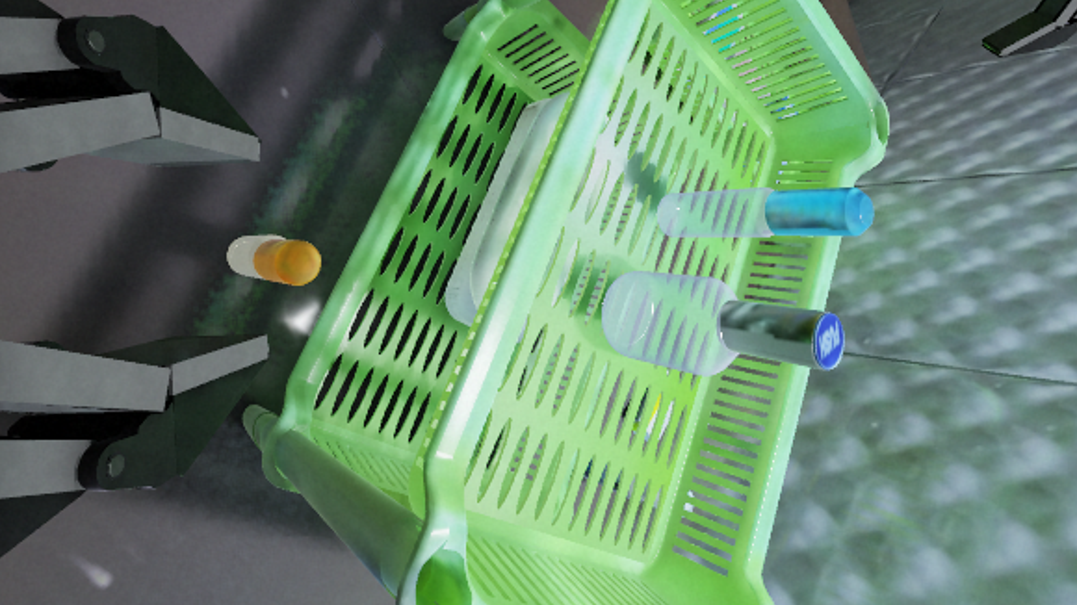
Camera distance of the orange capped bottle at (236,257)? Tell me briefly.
Along the camera's viewing axis, the orange capped bottle at (236,257) is 29.9 cm out.
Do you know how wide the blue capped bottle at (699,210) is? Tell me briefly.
In reality, the blue capped bottle at (699,210) is 2.1 cm wide.
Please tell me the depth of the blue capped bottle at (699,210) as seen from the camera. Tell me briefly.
The blue capped bottle at (699,210) sits 27.5 cm from the camera.
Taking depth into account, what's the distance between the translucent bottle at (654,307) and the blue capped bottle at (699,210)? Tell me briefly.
The translucent bottle at (654,307) and the blue capped bottle at (699,210) are 5.8 cm apart.
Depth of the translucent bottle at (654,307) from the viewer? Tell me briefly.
The estimated depth of the translucent bottle at (654,307) from the camera is 24.5 cm.
